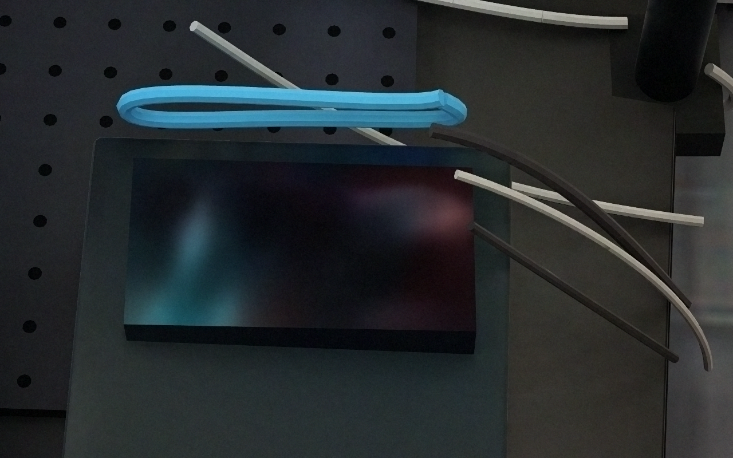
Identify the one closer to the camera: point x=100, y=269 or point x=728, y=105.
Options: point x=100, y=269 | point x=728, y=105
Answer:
point x=100, y=269
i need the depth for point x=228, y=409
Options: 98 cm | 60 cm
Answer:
98 cm
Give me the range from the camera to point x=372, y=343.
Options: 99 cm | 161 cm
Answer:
99 cm
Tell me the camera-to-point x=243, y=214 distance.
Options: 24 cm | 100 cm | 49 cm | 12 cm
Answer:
100 cm
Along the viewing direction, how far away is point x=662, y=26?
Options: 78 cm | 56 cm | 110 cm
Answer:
110 cm
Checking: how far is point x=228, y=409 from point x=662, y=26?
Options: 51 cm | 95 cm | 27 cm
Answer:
27 cm
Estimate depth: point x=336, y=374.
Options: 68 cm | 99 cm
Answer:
99 cm
